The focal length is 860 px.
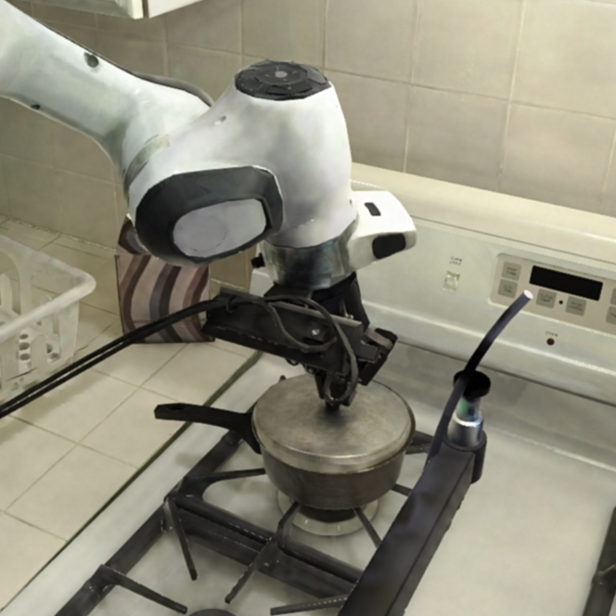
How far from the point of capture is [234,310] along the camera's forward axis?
69.4 centimetres

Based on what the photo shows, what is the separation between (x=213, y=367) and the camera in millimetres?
1056

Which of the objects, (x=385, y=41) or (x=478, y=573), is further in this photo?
(x=385, y=41)

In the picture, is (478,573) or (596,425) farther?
(596,425)

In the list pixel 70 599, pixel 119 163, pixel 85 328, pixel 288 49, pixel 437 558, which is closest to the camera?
pixel 119 163

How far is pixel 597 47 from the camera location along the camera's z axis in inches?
32.77

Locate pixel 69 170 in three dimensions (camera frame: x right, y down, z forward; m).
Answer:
(-0.353, -0.203, 1.259)

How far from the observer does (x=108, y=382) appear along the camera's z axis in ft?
3.373

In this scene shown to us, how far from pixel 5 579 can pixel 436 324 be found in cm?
48.4

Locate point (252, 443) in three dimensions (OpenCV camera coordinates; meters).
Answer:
(-0.056, 0.137, 0.883)

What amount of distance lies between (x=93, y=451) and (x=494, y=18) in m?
0.618

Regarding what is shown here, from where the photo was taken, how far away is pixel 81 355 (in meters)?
1.071

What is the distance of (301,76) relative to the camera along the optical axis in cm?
61.7

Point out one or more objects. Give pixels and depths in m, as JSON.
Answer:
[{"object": "metal pot", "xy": [347, 493], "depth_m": 0.825}, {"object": "burner grate", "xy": [111, 573], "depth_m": 0.769}]

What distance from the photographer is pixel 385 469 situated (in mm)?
827

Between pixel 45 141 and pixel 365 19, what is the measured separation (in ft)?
1.828

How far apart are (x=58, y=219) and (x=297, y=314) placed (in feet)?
2.481

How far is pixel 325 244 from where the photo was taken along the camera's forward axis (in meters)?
0.677
